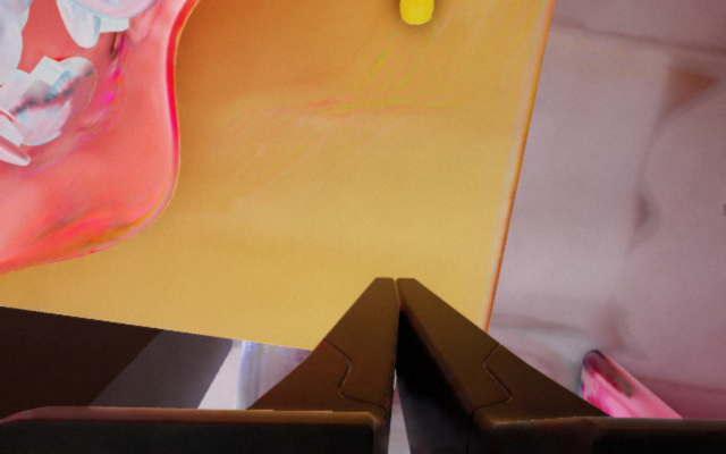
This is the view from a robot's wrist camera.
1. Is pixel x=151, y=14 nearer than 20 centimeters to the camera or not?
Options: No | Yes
Yes
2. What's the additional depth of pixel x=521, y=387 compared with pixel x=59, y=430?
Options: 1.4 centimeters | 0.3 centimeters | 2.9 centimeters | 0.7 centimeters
2.9 centimeters
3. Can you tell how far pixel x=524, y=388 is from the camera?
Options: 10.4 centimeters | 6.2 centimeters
6.2 centimeters
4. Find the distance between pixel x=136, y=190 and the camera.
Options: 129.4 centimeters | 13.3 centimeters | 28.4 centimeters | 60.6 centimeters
13.3 centimeters
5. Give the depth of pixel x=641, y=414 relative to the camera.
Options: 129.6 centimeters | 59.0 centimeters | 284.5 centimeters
59.0 centimeters
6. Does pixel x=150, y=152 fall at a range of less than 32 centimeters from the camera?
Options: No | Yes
Yes
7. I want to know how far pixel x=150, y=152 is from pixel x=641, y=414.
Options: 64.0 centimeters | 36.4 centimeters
64.0 centimeters
